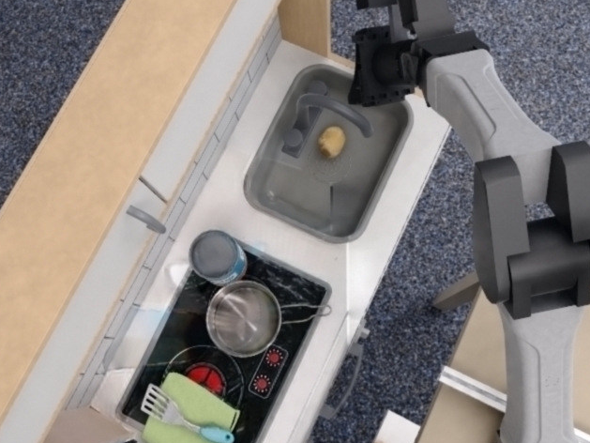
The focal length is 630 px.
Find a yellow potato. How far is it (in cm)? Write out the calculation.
Position in the image: (331, 147)
Edges: (321, 154), (342, 129)
Span in pixels = sqrt((342 - 321)^2 + (154 - 129)^2) = 33 px
Actual span: about 4.9 cm
Depth = focal length * actual span / span in pixels = 630 * 4.9 / 33 = 93.5 cm
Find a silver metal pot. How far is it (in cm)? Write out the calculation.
Position in the image: (243, 325)
Edges: (247, 280), (277, 334)
Span in pixels = sqrt((277 - 247)^2 + (334 - 280)^2) = 62 px
Actual span: about 8.1 cm
Depth = focal length * actual span / span in pixels = 630 * 8.1 / 62 = 82.3 cm
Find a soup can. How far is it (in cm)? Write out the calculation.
Position in the image: (216, 258)
Edges: (200, 276), (235, 241)
Span in pixels = sqrt((235 - 200)^2 + (276 - 241)^2) = 49 px
Actual span: about 6.2 cm
Depth = focal length * actual span / span in pixels = 630 * 6.2 / 49 = 79.7 cm
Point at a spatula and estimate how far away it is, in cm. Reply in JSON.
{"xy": [214, 435], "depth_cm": 81.9}
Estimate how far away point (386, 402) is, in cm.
133.7
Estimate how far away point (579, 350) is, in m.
0.80
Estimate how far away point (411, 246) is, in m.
1.41
